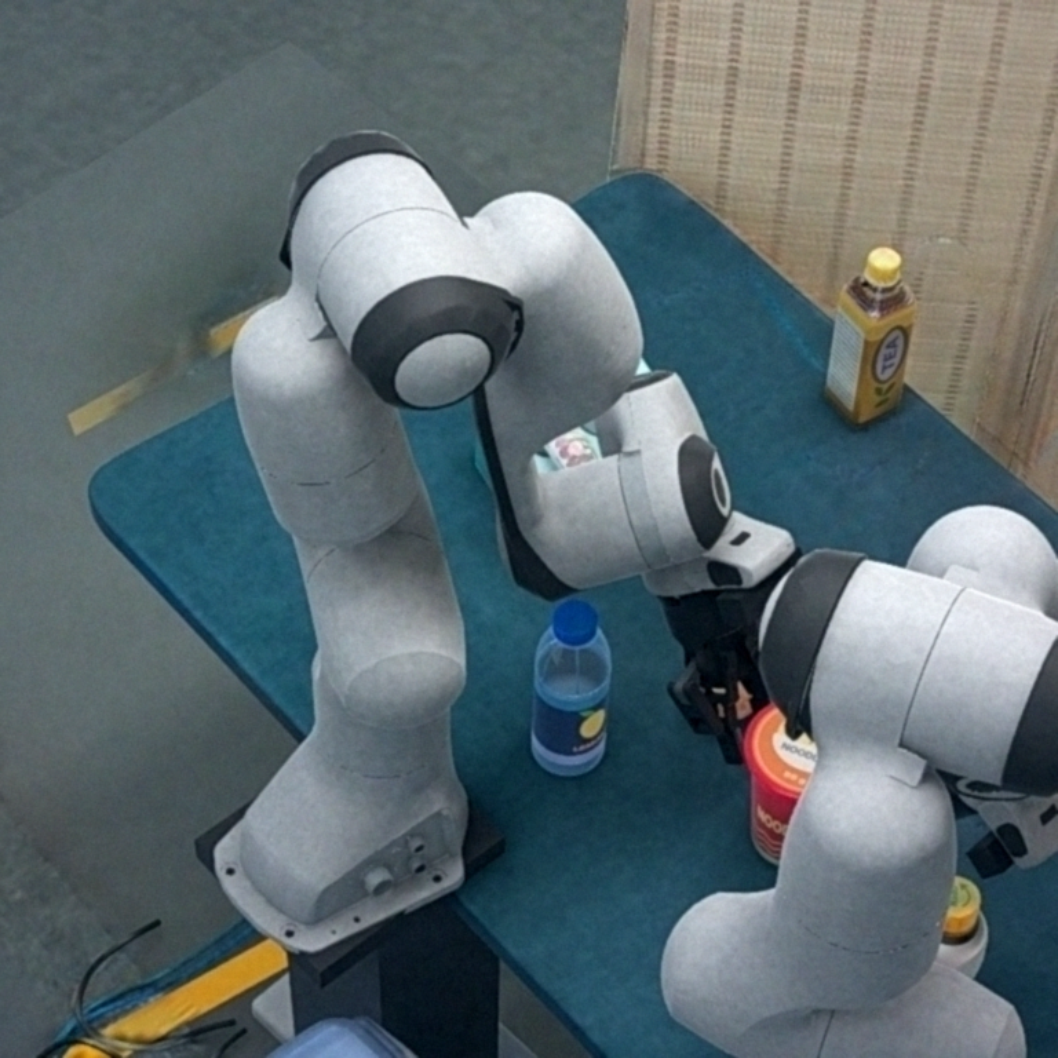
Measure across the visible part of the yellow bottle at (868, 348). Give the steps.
Actual size ≈ 7.2 cm
Endpoints: (832, 343), (907, 355)
Size in pixels = √((907 - 832)² + (355 - 343)²) = 76 px
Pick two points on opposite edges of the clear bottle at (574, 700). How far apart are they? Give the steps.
Actual size ≈ 6.4 cm
Endpoints: (533, 698), (607, 702)
Size in pixels = √((607 - 533)² + (702 - 698)²) = 74 px
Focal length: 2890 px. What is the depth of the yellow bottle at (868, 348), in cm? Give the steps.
Distance from the camera = focal length × actual size / size in pixels = 2890 × 7.2 / 76 = 273.8 cm
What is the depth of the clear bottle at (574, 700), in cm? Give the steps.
Distance from the camera = focal length × actual size / size in pixels = 2890 × 6.4 / 74 = 249.9 cm
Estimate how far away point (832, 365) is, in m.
2.767
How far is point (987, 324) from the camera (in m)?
3.255
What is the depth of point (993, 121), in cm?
300.7
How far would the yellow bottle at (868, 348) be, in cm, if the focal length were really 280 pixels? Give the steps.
Distance from the camera = focal length × actual size / size in pixels = 280 × 7.2 / 76 = 26.5 cm
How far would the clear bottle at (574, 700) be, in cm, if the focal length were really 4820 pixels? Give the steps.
Distance from the camera = focal length × actual size / size in pixels = 4820 × 6.4 / 74 = 416.9 cm
